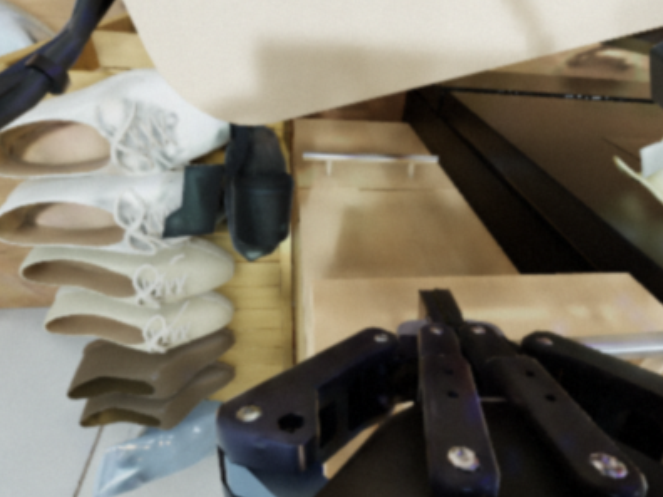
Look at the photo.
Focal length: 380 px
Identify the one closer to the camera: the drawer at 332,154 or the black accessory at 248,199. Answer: the black accessory
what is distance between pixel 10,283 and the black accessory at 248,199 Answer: 40.9 in
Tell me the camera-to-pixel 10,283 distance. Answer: 41.6 in
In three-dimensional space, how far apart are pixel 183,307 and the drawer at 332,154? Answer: 11.4 in
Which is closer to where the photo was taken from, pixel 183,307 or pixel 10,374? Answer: pixel 183,307
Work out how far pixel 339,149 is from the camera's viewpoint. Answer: 25.6 in
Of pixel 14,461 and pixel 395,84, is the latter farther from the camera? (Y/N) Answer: N
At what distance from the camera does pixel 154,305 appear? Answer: 18.5 in
